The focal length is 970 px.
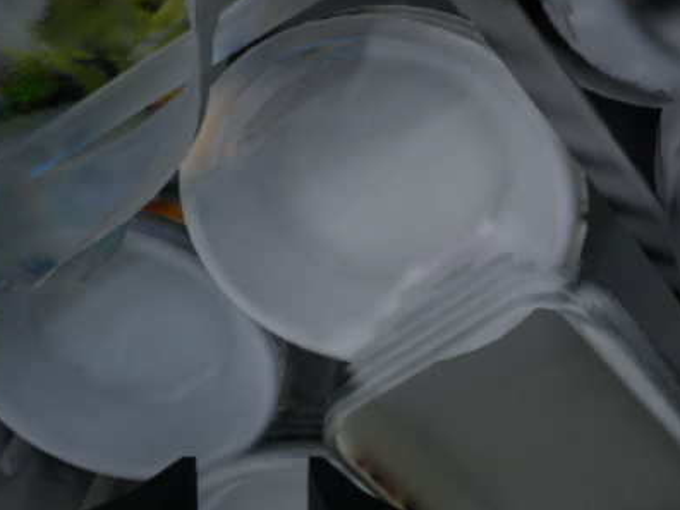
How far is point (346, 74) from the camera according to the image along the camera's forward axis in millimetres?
186

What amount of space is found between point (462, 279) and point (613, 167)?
47mm

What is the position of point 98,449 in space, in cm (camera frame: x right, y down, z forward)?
(-6.0, 4.8, 24.1)

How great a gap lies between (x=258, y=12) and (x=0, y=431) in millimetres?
137

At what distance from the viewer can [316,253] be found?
0.21 meters

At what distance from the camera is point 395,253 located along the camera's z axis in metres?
0.21

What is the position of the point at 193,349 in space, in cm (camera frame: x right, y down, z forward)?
(-3.5, 2.3, 23.4)

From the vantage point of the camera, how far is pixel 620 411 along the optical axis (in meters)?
0.21

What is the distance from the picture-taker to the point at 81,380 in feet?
0.80

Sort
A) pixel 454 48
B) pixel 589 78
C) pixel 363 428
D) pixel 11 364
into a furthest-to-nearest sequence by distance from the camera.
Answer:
pixel 11 364, pixel 363 428, pixel 589 78, pixel 454 48

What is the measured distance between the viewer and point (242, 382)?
0.23 m

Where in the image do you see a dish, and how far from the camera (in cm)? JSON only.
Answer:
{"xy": [370, 184], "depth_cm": 19.9}

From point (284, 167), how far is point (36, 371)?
0.09 m

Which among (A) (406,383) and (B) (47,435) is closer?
(A) (406,383)

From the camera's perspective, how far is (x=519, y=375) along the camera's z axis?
207 mm

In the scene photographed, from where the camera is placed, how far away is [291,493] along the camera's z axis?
24.6 centimetres

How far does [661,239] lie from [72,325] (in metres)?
0.14

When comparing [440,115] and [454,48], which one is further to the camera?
[440,115]
